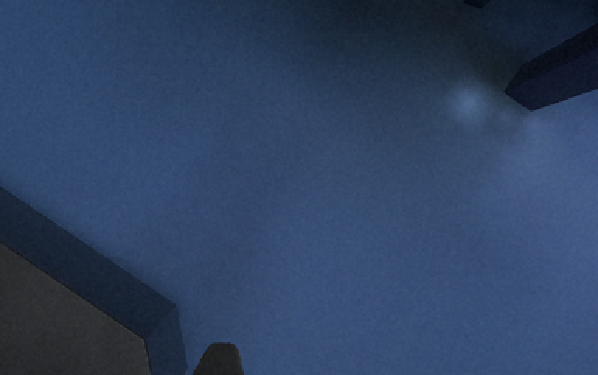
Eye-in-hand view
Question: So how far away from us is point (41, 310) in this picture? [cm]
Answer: 64.0 centimeters.

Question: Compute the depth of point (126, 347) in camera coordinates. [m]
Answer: 0.643 meters.

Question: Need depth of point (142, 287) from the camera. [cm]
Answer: 82.6 centimeters.

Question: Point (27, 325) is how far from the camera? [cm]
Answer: 63.9 centimeters.

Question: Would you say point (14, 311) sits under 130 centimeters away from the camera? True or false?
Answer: True.

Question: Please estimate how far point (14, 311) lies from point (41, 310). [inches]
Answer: 1.1 inches.

